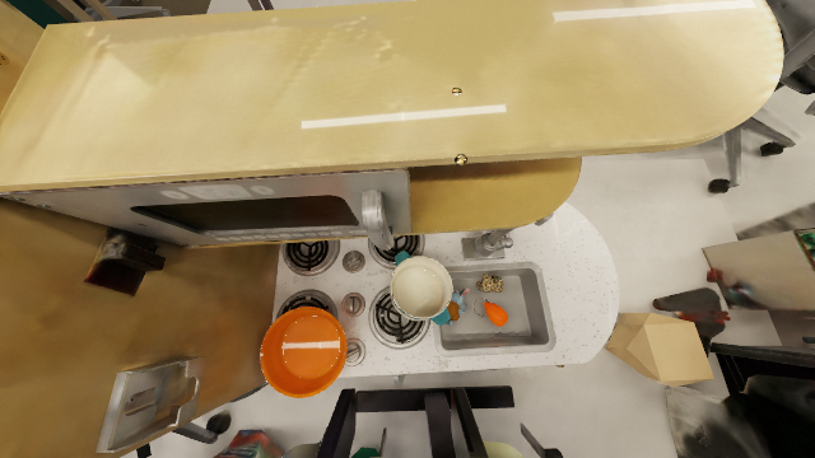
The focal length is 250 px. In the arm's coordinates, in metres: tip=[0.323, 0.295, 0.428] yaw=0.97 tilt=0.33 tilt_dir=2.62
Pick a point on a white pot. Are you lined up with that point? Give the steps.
White pot: at (425, 290)
Where the gripper would land: (412, 329)
Offset right in the picture: about 0.031 m
Offset up in the picture: about 0.079 m
Picture right, in the arm's axes = (cos(yaw), sin(yaw)) = (cos(0.97), sin(0.97)) = (0.565, 0.825)
Picture up, in the arm's axes = (-sin(yaw), cos(yaw)) = (-0.825, 0.565)
Move = offset right * picture right + offset up * picture up = 0.031 * (0.565, 0.825) + 0.079 * (-0.825, 0.565) = (-0.048, 0.070) m
Target = tip + move = (0.323, 0.295) + (-0.048, 0.070) = (0.275, 0.365) m
Distance to move = sqrt((-0.048)^2 + 0.070^2) = 0.085 m
Lined up (within 0.02 m)? 0.085 >= 0.02, so no
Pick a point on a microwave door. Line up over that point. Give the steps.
Microwave door: at (301, 211)
Where the gripper would land: (412, 329)
Offset right in the picture: about -0.114 m
Offset up in the picture: about 0.141 m
Picture right, in the arm's axes = (cos(yaw), sin(yaw)) = (cos(0.97), sin(0.97)) = (0.565, 0.825)
Picture up, in the arm's axes = (-sin(yaw), cos(yaw)) = (-0.825, 0.565)
Move = offset right * picture right + offset up * picture up = -0.114 * (0.565, 0.825) + 0.141 * (-0.825, 0.565) = (-0.181, -0.014) m
Target = tip + move = (0.323, 0.295) + (-0.181, -0.014) = (0.142, 0.281) m
Distance to move = sqrt((-0.181)^2 + (-0.014)^2) = 0.182 m
Lined up to begin with (within 0.02 m)? 0.182 >= 0.02, so no
